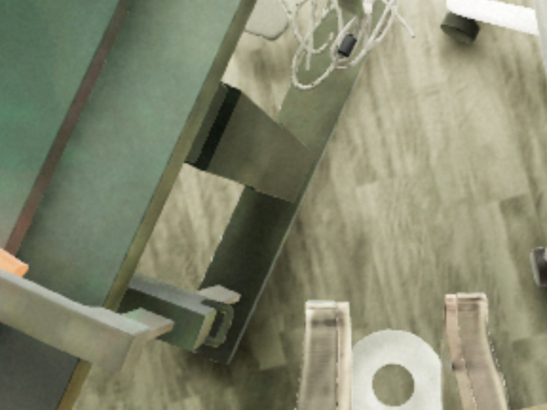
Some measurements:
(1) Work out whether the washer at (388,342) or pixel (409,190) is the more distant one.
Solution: pixel (409,190)
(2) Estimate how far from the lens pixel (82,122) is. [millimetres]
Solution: 358 millimetres
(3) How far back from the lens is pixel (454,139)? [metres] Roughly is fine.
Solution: 1.17 metres
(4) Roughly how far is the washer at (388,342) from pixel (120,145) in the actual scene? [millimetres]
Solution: 236 millimetres
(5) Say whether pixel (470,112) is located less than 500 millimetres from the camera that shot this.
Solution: nope
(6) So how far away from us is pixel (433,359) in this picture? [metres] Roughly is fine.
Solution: 0.14 metres
